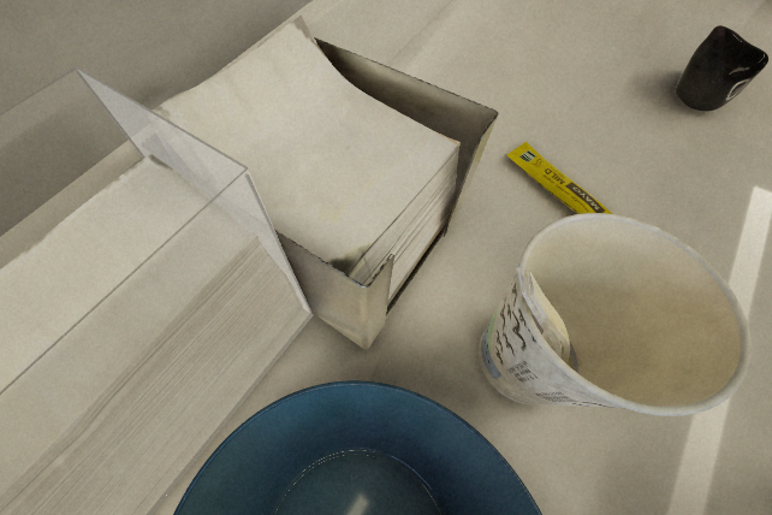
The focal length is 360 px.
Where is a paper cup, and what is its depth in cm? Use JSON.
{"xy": [639, 326], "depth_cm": 19.0}
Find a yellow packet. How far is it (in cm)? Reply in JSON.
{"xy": [526, 158], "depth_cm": 32.8}
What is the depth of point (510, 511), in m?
0.167
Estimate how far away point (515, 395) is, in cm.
21.9
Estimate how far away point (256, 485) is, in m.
0.198
